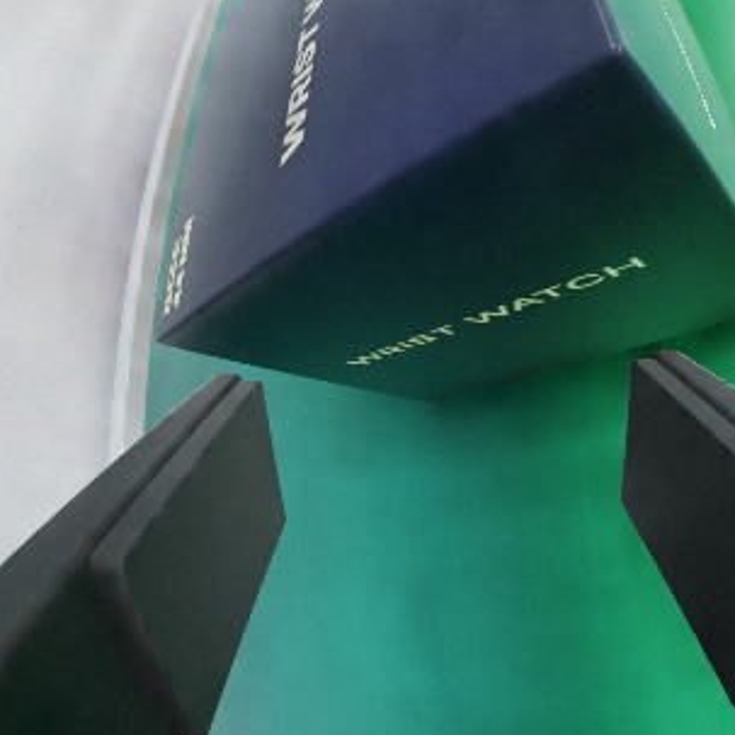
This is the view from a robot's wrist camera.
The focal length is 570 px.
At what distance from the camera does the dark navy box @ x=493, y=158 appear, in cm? 5.0 cm.
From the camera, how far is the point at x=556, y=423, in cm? 11.6 cm.
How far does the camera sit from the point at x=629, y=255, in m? 0.068 m.
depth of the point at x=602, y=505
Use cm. 10.4 cm.
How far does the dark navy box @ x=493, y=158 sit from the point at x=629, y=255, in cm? 2.9 cm.
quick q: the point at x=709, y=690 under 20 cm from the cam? Yep.
